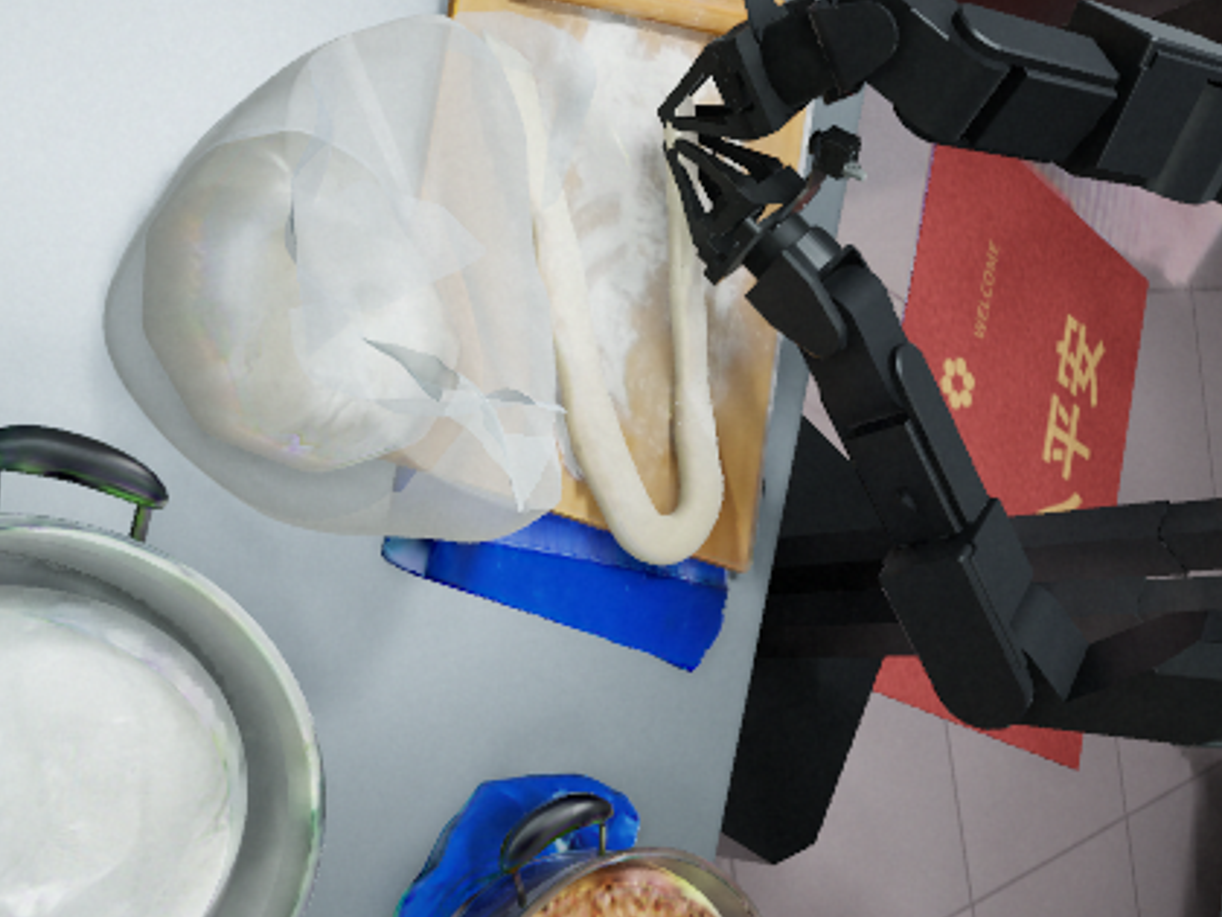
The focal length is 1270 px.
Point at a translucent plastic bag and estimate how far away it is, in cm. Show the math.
Position in the image: (370, 344)
Edge pixels: (320, 532), (363, 29)
Size in the image = √((363 - 320)² + (532 - 29)²) = 505 px
True size ≈ 27.8 cm
Depth = focal length × true size / size in the image = 1270 × 27.8 / 505 = 69.9 cm
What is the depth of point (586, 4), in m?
0.935
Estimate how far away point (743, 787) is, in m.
1.795
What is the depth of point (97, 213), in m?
0.735
